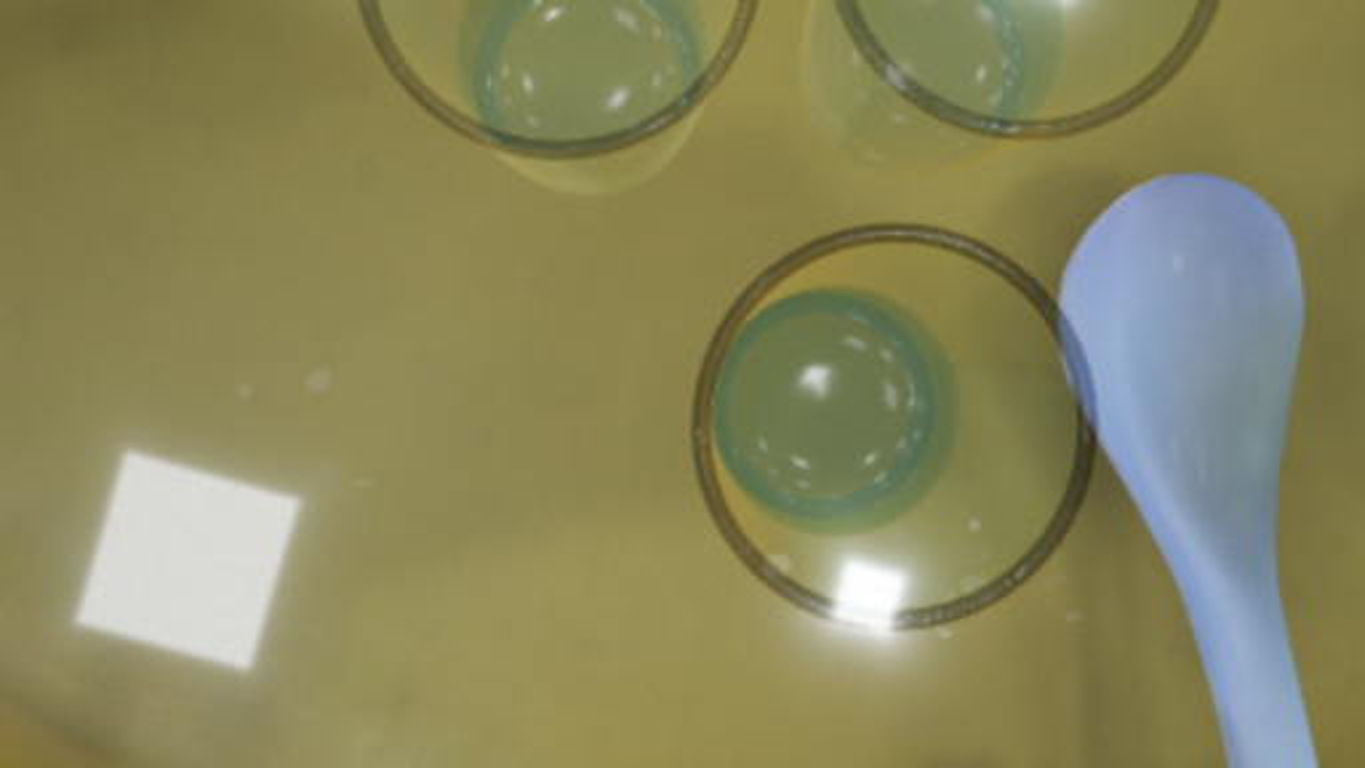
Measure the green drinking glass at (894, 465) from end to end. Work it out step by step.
Real size ~ 5.1 cm
Endpoints: (894, 222), (894, 632)
Size in pixels = 632 - 222 = 410 px
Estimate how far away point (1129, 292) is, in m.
0.227
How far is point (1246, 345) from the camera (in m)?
0.223
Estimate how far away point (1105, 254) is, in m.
0.224
